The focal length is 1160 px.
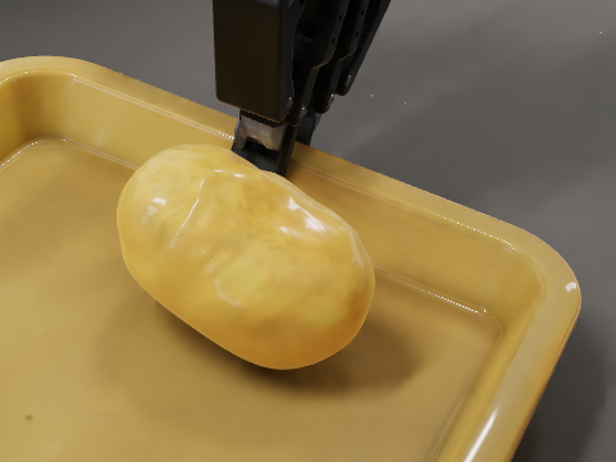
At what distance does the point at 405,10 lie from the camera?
66.6 centimetres

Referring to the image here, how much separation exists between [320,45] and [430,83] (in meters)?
0.182

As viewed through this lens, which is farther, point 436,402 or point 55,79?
point 55,79

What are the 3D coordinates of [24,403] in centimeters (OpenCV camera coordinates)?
(-9.4, 5.8, 38.7)

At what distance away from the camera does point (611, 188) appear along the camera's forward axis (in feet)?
1.810

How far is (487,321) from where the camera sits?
17.52 inches

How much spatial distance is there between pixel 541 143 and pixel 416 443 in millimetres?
229

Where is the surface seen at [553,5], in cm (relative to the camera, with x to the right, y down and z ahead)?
(14.6, -13.4, 69.2)

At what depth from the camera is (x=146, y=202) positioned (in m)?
0.384

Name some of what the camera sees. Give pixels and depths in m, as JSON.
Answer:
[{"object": "yellow potato", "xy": [211, 260], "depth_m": 0.375}]

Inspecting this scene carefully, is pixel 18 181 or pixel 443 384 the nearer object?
pixel 443 384

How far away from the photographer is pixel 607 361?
459 millimetres

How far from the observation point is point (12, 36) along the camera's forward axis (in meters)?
0.596

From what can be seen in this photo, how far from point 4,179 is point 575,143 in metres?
0.277

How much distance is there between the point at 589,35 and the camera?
26.33 inches

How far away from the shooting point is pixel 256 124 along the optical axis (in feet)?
1.460

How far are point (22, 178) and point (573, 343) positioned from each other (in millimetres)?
234

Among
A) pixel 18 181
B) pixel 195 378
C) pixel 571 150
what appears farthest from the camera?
pixel 571 150
